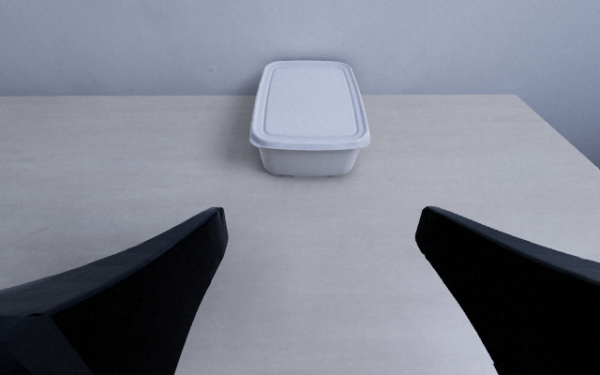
Query: How far does the surface at (413, 61) sit from the surface at (432, 174), in mm?
Result: 198
Query: How far is the surface at (442, 125) to the surface at (53, 198), in mm?
Result: 542
Query: is the surface at (261, 338) nearer to camera compared to the surface at (442, 125)
Result: Yep
Query: Depth to the surface at (523, 58), please. Report lengths in mm.
Result: 323
Query: Depth of the surface at (413, 61) from the viewer, in mm?
Result: 324
